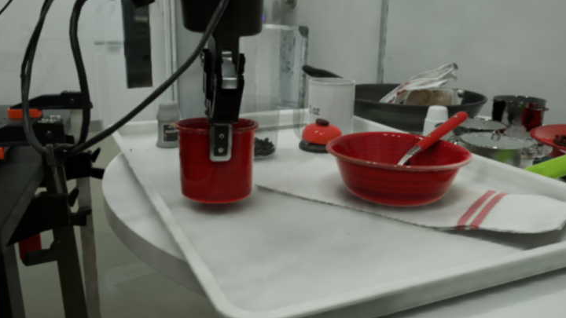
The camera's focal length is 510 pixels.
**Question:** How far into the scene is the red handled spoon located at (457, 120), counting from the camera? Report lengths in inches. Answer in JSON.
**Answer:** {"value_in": 25.4}

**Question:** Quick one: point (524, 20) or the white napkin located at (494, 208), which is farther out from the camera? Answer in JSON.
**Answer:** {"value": "point (524, 20)"}

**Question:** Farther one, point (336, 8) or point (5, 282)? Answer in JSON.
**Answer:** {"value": "point (336, 8)"}

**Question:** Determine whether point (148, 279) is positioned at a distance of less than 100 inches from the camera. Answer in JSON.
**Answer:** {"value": true}

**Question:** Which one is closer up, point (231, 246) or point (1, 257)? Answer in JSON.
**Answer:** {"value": "point (231, 246)"}

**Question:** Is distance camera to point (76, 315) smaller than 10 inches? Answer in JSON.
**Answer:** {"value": false}

